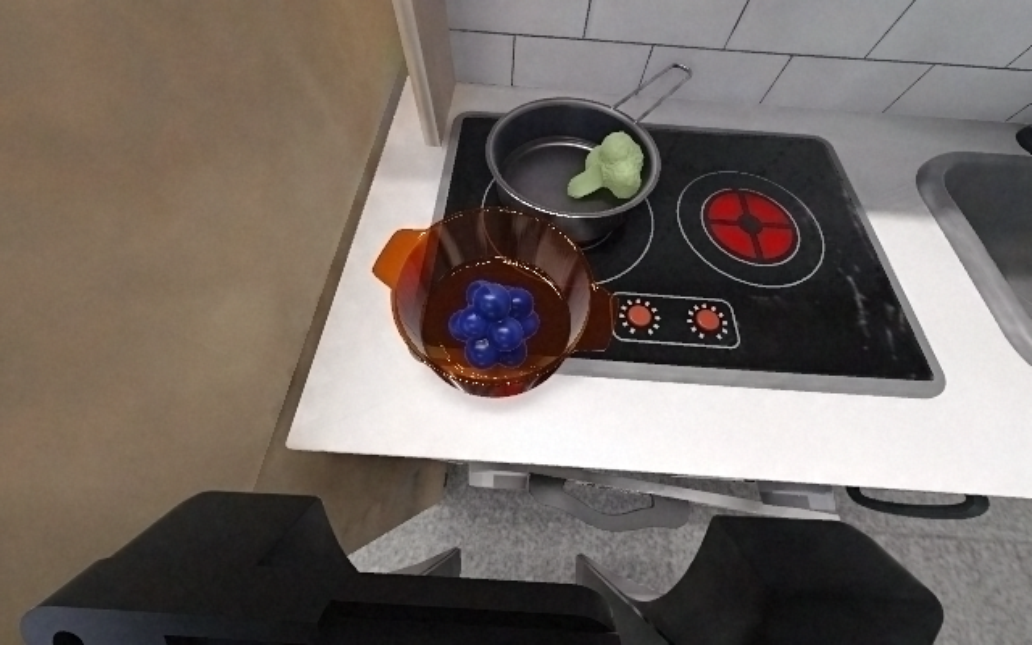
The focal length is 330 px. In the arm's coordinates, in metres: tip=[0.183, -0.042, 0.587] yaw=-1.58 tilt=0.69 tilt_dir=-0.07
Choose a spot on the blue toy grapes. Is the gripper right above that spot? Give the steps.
Blue toy grapes: pixel (499, 339)
Spot straight below the gripper: (506, 488)
Offset right in the image ≈ -0.013 m
Offset up in the image ≈ 0.085 m
Image right, in the arm's axes = (cos(yaw), sin(yaw)) = (cos(-1.58), sin(-1.58)) = (-0.009, -1.000)
Image up, in the arm's axes = (-sin(yaw), cos(yaw)) = (1.000, -0.009)
Move = offset right × image right + offset up × image up = -0.013 × (-0.009, -1.000) + 0.085 × (1.000, -0.009) = (0.085, 0.012) m
Goal = tip + move = (0.183, -0.042) + (0.085, 0.012) = (0.268, -0.030) m
Length of the move = √(0.085² + 0.012²) = 0.086 m
Lined up (within 0.02 m)? 0.086 ≥ 0.02, so no
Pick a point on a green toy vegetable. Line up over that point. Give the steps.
Green toy vegetable: pixel (620, 155)
Spot straight below the gripper: (506, 488)
Offset right in the image ≈ 0.048 m
Offset up in the image ≈ 0.197 m
Image right, in the arm's axes = (cos(yaw), sin(yaw)) = (cos(-1.58), sin(-1.58)) = (-0.009, -1.000)
Image up, in the arm's axes = (-sin(yaw), cos(yaw)) = (1.000, -0.009)
Move = offset right × image right + offset up × image up = 0.048 × (-0.009, -1.000) + 0.197 × (1.000, -0.009) = (0.197, -0.050) m
Goal = tip + move = (0.183, -0.042) + (0.197, -0.050) = (0.380, -0.092) m
Length of the move = √(0.197² + (-0.050)²) = 0.203 m
Lined up before moving (within 0.02 m)? 0.203 ≥ 0.02, so no
